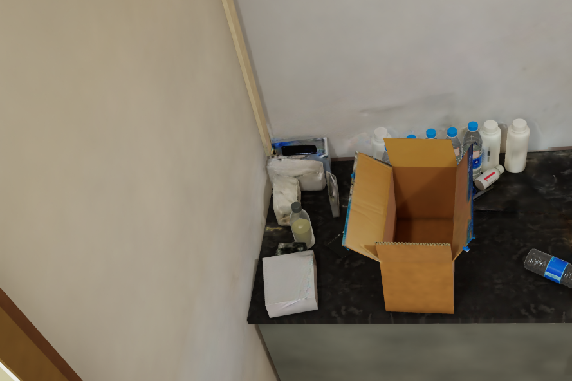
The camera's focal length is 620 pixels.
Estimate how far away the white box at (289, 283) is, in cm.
187.0
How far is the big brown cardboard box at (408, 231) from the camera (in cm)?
173.5
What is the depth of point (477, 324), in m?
1.757
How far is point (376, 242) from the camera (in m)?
1.505
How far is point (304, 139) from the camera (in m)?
2.127
